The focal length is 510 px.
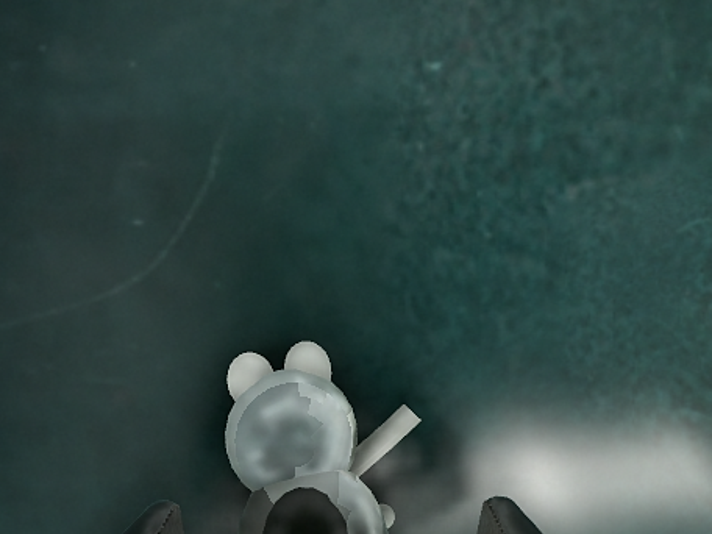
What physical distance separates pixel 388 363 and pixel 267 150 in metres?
0.048

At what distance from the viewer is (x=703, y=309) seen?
0.103m

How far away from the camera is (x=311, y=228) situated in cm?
9.9

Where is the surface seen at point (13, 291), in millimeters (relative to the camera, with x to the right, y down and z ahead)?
(-66, 5, 99)

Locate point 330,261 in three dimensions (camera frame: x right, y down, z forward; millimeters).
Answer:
(-5, -1, 100)

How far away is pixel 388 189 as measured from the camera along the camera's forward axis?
0.098 metres

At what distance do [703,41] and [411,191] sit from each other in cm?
6.2

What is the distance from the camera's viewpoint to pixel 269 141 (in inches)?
3.79

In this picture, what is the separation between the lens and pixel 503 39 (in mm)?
95

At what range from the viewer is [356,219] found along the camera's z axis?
99 millimetres

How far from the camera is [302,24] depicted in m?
0.093

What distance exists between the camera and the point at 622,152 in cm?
9.8

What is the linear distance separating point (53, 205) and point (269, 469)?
0.063 m

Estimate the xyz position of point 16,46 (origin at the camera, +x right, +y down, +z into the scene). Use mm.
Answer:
(-62, -40, 93)

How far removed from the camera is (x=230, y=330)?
0.101 metres

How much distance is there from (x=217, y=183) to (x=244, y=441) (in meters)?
0.047
